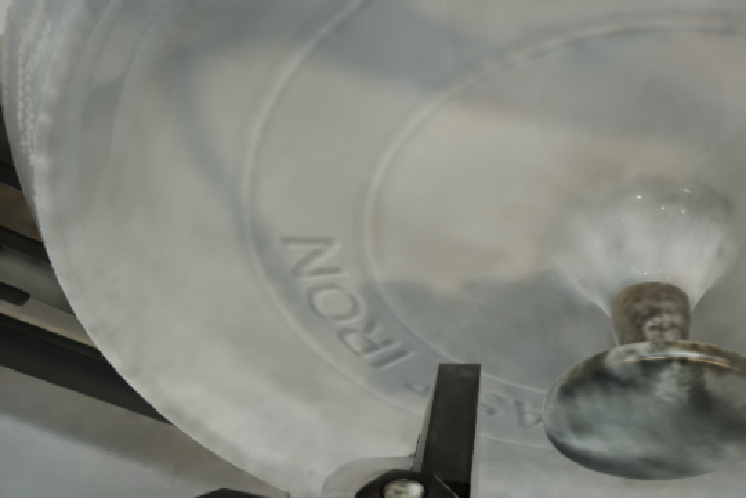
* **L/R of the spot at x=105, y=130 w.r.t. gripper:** left
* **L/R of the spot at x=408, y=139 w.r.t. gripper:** left
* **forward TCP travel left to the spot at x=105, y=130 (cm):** 1.0
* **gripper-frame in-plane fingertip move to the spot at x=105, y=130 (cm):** left: 9.4 and up: 4.2
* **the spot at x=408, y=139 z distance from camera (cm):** 17.6
